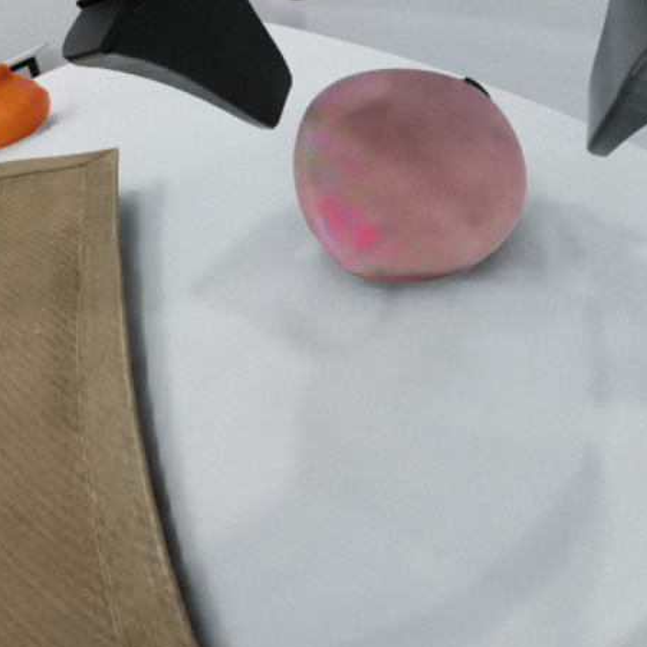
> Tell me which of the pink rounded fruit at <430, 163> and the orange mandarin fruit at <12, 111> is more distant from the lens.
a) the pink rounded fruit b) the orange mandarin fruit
b
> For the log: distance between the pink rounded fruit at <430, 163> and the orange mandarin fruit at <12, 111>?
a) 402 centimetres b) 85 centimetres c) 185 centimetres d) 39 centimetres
d
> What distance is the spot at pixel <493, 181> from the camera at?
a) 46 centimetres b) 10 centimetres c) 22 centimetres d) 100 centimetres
b
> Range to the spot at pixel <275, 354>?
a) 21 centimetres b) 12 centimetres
b
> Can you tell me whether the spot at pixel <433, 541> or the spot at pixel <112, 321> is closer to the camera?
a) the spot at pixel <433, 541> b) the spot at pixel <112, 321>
a
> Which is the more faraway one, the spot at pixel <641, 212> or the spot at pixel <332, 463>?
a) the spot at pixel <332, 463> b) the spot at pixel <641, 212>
b
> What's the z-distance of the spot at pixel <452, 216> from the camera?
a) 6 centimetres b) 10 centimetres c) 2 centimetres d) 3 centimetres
b
